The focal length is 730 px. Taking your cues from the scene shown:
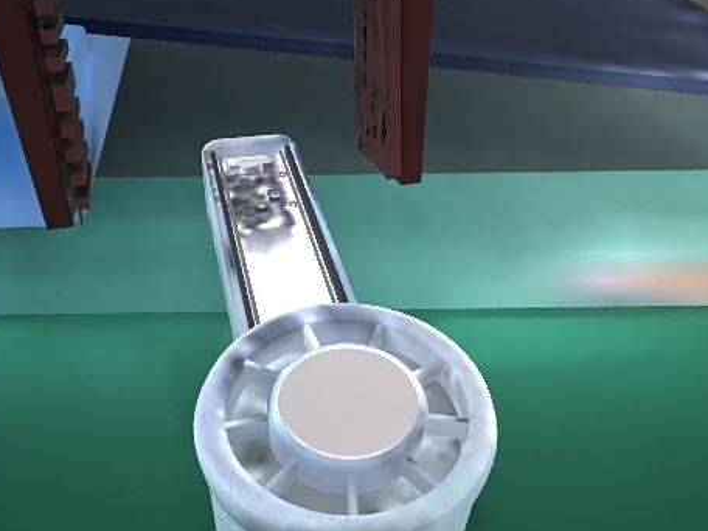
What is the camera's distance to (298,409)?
13.0 centimetres

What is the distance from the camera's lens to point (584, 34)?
24.0 cm

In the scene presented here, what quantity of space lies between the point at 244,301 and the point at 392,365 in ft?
0.173

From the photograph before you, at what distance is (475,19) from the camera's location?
245mm

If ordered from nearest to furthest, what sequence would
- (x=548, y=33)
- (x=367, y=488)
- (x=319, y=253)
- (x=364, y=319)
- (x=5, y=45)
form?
(x=5, y=45)
(x=367, y=488)
(x=364, y=319)
(x=319, y=253)
(x=548, y=33)

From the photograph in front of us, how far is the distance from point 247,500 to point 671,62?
0.189 meters

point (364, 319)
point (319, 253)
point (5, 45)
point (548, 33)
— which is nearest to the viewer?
point (5, 45)

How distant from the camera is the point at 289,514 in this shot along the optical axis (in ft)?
0.379

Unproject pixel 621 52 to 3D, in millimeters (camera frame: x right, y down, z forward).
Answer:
(86, -68, 231)

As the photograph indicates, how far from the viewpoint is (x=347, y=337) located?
15.4cm

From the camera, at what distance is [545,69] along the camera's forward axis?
221 millimetres

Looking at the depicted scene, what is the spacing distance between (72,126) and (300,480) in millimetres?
70

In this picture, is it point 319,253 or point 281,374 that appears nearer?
point 281,374

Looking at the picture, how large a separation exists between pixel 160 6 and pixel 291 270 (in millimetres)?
106

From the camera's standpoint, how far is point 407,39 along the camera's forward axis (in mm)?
122

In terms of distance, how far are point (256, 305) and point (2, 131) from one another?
10.2 centimetres

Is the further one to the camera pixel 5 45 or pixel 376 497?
pixel 376 497

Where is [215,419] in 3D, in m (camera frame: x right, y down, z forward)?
(-0.024, 0.027, 0.129)

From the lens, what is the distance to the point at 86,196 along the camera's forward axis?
12.0 centimetres

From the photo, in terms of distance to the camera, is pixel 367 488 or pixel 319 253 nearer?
pixel 367 488

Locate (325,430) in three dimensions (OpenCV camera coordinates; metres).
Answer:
(-0.005, 0.029, 0.127)

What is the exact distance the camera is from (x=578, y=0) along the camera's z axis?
26.6 centimetres
